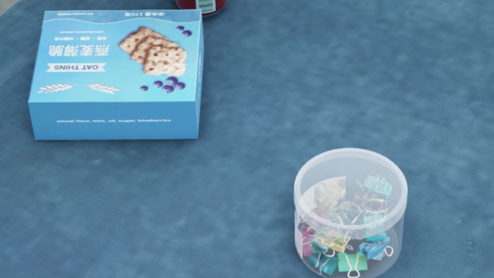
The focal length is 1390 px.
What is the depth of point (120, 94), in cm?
132.3
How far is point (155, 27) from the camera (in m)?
1.388
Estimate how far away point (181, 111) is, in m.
1.324
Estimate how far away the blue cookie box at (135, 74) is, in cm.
134.1
